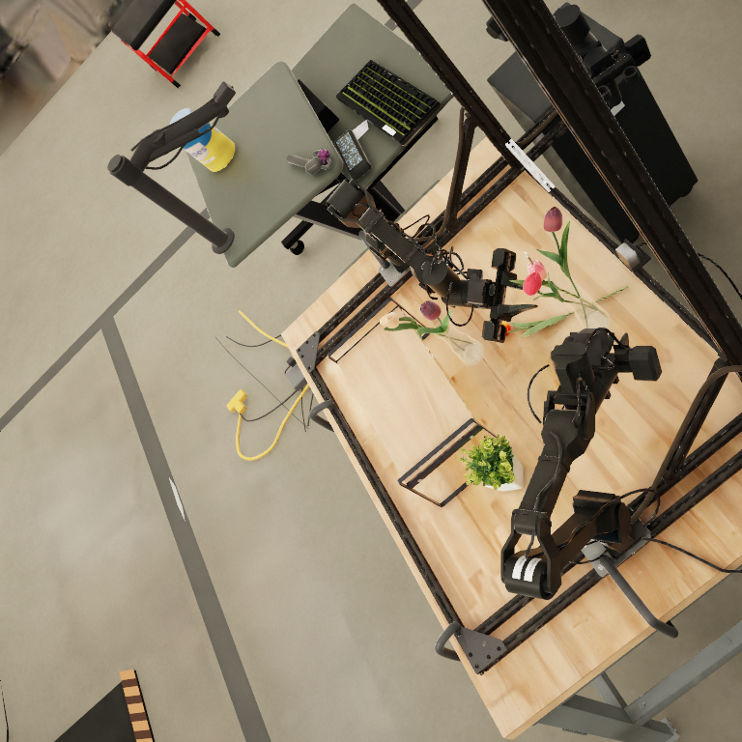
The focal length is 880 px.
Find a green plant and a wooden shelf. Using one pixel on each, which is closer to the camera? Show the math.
Green plant: pixel (501, 462), depth ≈ 169.5 cm
Wooden shelf: pixel (406, 371), depth ≈ 189.3 cm
Compare the depths: 169.5 < 189.3
Closer to the camera: green plant
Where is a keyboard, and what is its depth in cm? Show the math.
Location: (382, 98)
Edges: (371, 123), (403, 79)
Size in the image = √((403 − 371)² + (123 − 79)²) = 54 px
Physical size ≈ 15.4 cm
Depth = focal length × physical size / size in the image = 880 × 15.4 / 54 = 251.0 cm
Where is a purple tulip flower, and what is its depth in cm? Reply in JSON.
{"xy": [428, 309], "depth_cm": 171.1}
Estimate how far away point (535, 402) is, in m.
1.850
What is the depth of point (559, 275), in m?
1.942
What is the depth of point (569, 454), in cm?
138.2
